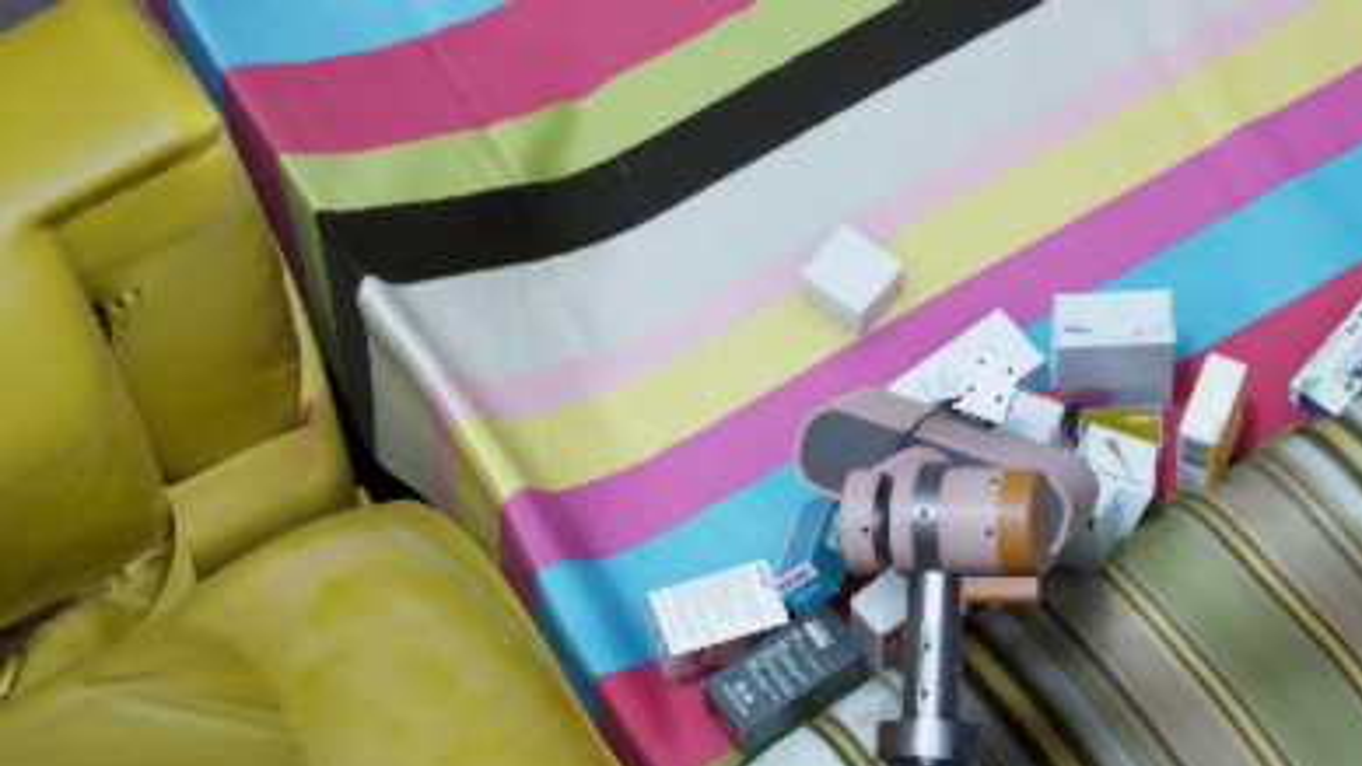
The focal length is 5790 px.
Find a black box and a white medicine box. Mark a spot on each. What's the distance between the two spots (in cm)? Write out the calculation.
Black box: at (779, 694), depth ≈ 310.9 cm
White medicine box: at (719, 624), depth ≈ 311.9 cm
Gap across the image ≈ 5.0 cm
Depth gap = 311.9 - 310.9 = 1.0 cm
Straight-line distance = sqrt(gap across the image^2 + depth gap^2) = sqrt(5.0^2 + 1.0^2) = 5.1 cm
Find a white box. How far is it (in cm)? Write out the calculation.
Position in the image: (1122, 369)
Opposite edges: (1050, 349), (1175, 349)
Apparent span = 1175 - 1050 = 125 px
True span ≈ 6.9 cm
Distance = focal length * true span / apparent span = 5790 * 6.9 / 125 = 319.6 cm
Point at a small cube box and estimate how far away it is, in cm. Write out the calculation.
Position in the image: (866, 285)
Opposite edges: (815, 255), (889, 307)
Apparent span = sqrt((889 - 815)^2 + (307 - 255)^2) = 90 px
True span ≈ 5.1 cm
Distance = focal length * true span / apparent span = 5790 * 5.1 / 90 = 328.1 cm
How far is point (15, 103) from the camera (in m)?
2.983
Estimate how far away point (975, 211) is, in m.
3.268
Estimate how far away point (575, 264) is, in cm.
323.2
